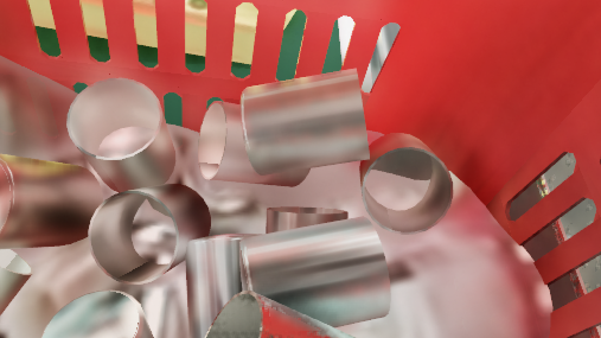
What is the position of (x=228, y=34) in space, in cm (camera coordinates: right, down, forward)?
(-2.1, -4.0, 14.7)

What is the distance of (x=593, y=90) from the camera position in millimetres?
119

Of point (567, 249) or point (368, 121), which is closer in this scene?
point (567, 249)

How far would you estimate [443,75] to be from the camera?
0.155 m

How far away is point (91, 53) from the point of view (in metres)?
0.236

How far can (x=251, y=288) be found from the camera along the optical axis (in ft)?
0.361

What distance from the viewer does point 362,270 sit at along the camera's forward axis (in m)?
0.114

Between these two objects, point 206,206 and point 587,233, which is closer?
point 587,233

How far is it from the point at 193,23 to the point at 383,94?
0.432 feet

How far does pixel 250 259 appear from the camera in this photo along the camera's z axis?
11.3 centimetres

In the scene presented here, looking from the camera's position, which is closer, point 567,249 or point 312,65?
point 567,249

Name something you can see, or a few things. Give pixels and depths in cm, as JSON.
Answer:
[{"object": "cap", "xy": [152, 166], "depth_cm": 14.7}]

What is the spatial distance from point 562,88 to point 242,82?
0.092 meters

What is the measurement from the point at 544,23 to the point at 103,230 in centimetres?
13.3

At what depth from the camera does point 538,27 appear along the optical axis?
131 millimetres

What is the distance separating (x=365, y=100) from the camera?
0.551 feet

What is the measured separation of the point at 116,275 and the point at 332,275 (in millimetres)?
62

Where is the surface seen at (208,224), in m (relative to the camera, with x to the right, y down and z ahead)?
(-0.030, 0.018, 0.160)
